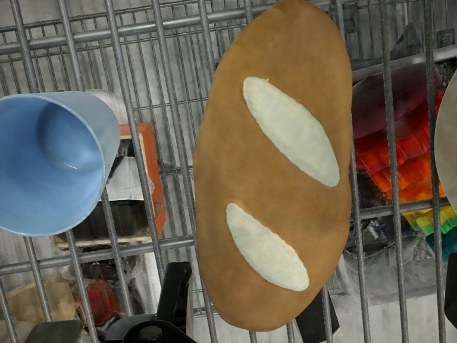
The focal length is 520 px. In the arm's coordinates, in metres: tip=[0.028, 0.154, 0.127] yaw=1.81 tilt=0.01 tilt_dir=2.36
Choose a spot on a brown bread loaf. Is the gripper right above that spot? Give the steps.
Brown bread loaf: at (297, 58)
Where the gripper would land: (296, 235)
Offset right in the picture ~ 0.000 m
Offset up in the picture ~ 0.067 m
Picture right, in the arm's axes = (cos(yaw), sin(yaw)) = (cos(1.81), sin(1.81)) = (-0.237, 0.972)
Picture up, in the arm's axes = (-sin(yaw), cos(yaw)) = (-0.972, -0.237)
Move = offset right * picture right + offset up * picture up = 0.000 * (-0.237, 0.972) + 0.067 * (-0.972, -0.237) = (-0.065, -0.016) m
New position = tip + move = (0.028, 0.154) + (-0.065, -0.016) = (-0.037, 0.138) m
Distance to move = sqrt((-0.065)**2 + (-0.016)**2) = 0.067 m
Lined up (within 0.02 m)? 0.067 >= 0.02, so no
